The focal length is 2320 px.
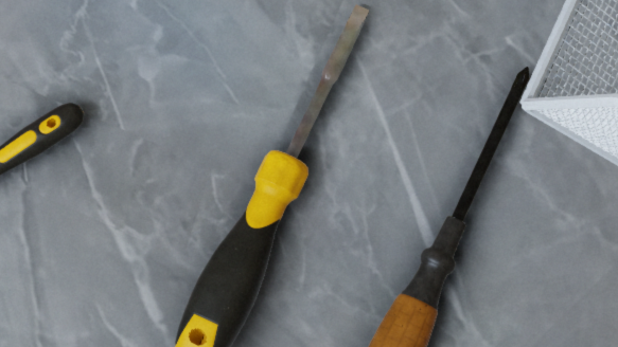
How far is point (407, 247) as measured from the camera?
1.030 m

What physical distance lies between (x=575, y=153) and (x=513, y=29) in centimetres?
6.3

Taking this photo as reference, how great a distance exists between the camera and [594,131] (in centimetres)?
70.3

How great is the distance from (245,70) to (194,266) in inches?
3.63

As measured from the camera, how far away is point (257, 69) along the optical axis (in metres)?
1.055

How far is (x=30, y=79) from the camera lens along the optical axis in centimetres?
107.1

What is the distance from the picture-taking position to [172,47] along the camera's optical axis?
1063 millimetres

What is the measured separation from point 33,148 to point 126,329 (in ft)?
0.304

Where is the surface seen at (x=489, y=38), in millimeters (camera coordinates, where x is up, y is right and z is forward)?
(61, 81, 1040)

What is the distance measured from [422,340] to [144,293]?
5.16 inches

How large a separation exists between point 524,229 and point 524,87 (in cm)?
6.3

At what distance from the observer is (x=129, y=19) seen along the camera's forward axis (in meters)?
1.068

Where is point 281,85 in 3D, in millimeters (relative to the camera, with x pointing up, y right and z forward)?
(40, -12, 1052)

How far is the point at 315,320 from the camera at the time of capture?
3.385ft

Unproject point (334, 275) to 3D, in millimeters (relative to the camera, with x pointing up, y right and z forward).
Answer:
(-46, 11, 1034)

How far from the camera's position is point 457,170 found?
103.2cm

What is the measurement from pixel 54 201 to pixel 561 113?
1.349 feet

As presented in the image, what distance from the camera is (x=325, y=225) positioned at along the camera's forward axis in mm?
1038
